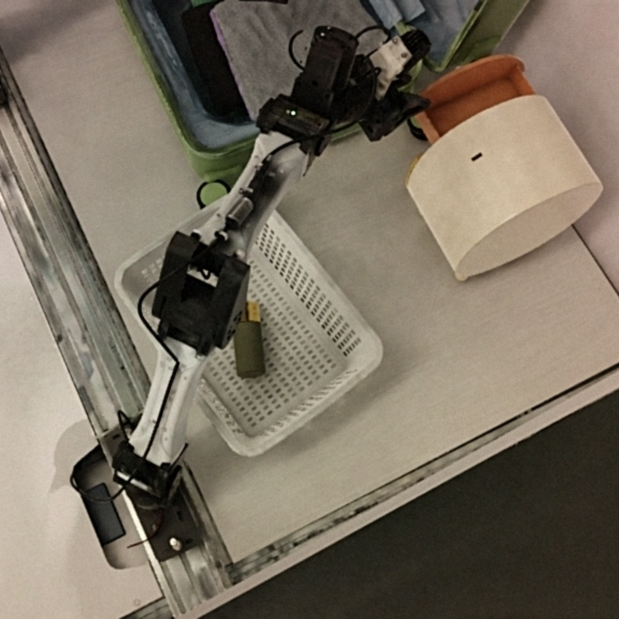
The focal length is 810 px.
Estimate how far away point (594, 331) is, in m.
1.306
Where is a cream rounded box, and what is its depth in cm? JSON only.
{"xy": [512, 177], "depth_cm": 110.2}
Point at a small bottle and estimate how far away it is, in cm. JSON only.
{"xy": [243, 351], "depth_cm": 122.5}
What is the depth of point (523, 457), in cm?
200.4
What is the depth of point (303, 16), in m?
1.335
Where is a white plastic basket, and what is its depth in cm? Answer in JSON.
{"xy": [374, 350], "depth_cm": 117.1}
